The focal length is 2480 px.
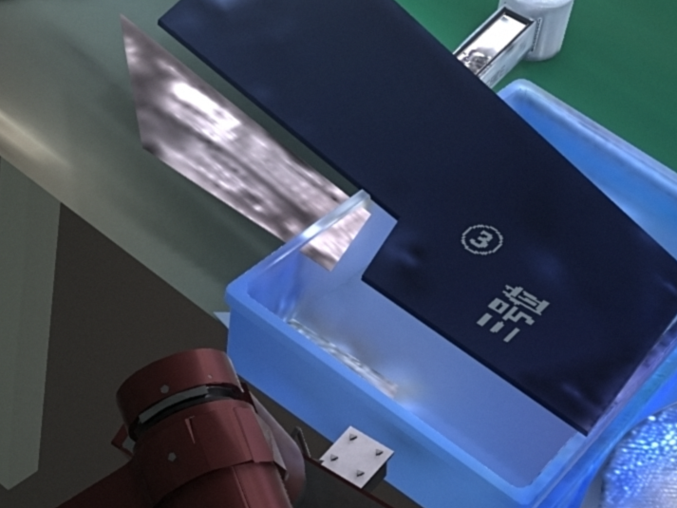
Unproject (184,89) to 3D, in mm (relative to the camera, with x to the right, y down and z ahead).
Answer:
(-101, -108, 1630)

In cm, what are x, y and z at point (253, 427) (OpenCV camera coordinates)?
(-3.5, 7.0, 100.2)

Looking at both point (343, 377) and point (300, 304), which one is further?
point (300, 304)

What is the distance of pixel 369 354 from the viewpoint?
1554mm

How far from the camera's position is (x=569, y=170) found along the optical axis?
63.62 inches

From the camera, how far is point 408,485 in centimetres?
146.8

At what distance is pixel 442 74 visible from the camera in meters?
1.671

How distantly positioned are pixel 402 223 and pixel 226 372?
549 millimetres

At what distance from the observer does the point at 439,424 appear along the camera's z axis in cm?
151.7

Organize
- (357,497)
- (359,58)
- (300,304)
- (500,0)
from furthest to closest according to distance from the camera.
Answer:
(500,0) → (359,58) → (300,304) → (357,497)

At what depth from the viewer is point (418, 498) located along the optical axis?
57.80 inches

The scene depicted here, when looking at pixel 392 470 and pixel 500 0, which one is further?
pixel 500 0

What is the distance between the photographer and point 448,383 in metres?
1.545

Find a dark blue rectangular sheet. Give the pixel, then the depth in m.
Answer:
[529,296], 1.522 m

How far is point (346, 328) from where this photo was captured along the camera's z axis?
1568mm

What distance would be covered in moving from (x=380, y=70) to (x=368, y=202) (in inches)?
4.98

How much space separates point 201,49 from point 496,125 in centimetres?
20.3

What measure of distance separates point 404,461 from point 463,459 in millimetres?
51
